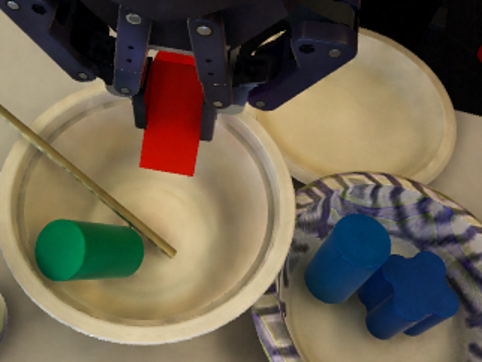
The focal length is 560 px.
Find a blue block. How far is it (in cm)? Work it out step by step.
Location: (336, 277)
Edge pixels: (326, 239), (366, 279)
Size in pixels = √((366 − 326)² + (279 − 239)²) = 57 px
Actual size ≈ 2.8 cm
Depth = focal length × actual size / size in pixels = 560 × 2.8 / 57 = 27.5 cm
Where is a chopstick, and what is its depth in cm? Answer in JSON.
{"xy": [96, 187], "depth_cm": 31.2}
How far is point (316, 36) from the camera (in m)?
0.197
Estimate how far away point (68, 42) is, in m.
0.230
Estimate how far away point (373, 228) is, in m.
0.286
